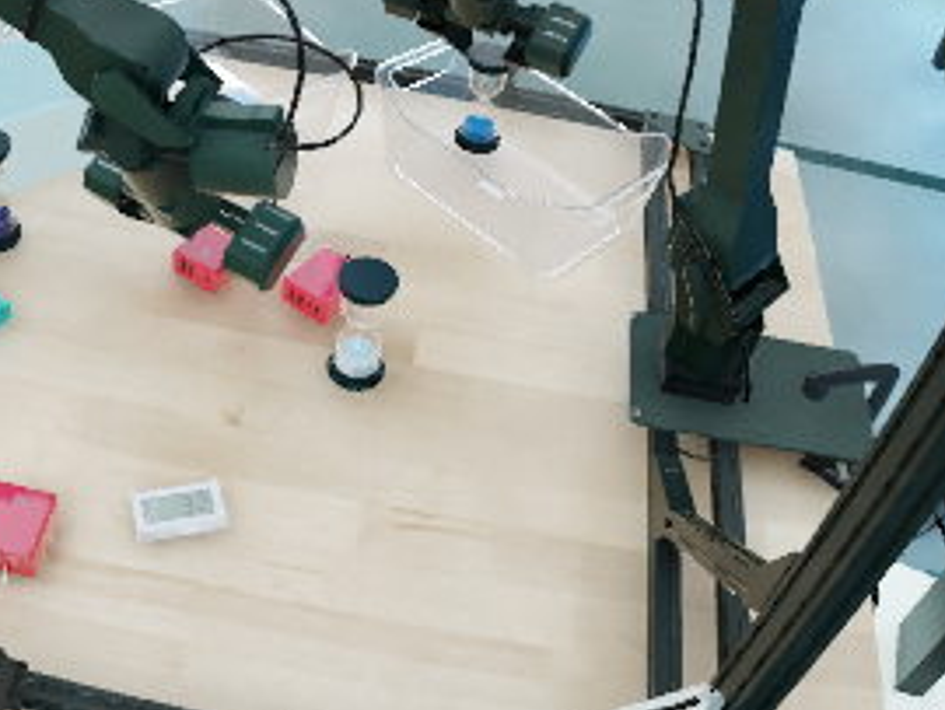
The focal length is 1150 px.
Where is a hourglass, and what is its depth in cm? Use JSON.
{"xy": [484, 71], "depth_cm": 105.0}
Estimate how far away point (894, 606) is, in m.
1.534
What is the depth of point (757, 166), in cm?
78.9
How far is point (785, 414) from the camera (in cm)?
90.7
